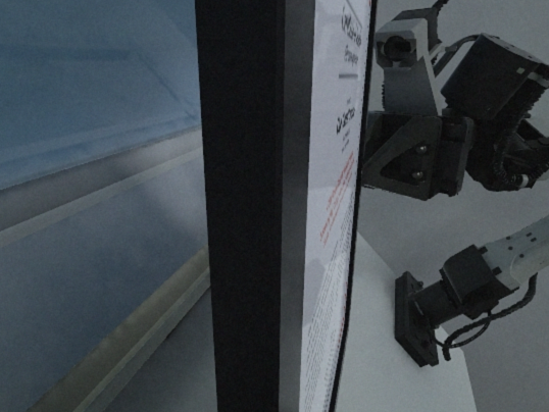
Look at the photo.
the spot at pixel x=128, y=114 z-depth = 31 centimeters
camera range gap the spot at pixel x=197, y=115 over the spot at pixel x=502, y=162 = 9 centimeters
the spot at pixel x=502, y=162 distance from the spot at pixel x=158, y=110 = 35 centimeters
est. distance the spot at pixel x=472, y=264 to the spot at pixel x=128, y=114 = 53 centimeters
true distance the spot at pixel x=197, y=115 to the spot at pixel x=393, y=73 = 25 centimeters
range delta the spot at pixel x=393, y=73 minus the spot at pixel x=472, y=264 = -26 centimeters
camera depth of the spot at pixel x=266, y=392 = 6 centimeters
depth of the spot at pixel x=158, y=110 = 36 centimeters
